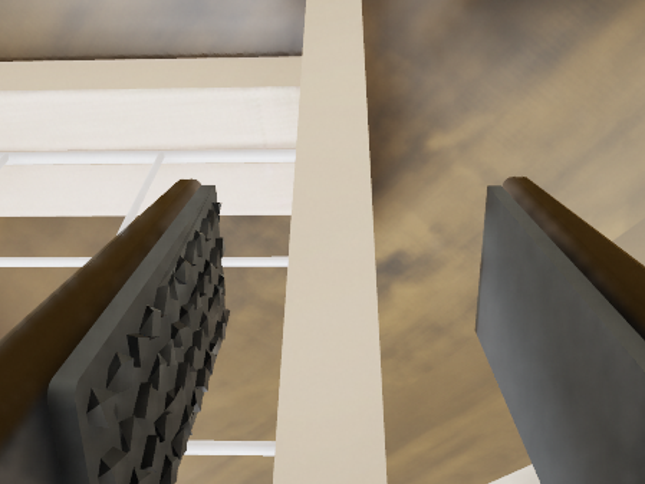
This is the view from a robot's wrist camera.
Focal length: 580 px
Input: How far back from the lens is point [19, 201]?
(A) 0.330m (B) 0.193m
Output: B
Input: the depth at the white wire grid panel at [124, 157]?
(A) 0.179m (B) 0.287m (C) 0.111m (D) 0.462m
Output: A
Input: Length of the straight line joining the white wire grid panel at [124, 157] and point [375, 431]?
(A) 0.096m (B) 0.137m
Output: B
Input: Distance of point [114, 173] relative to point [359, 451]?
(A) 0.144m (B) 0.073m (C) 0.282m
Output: A
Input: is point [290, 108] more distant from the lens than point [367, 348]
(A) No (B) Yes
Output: B
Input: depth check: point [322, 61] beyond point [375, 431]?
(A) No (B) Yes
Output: B
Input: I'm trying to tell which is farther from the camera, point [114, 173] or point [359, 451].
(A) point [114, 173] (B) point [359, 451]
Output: A
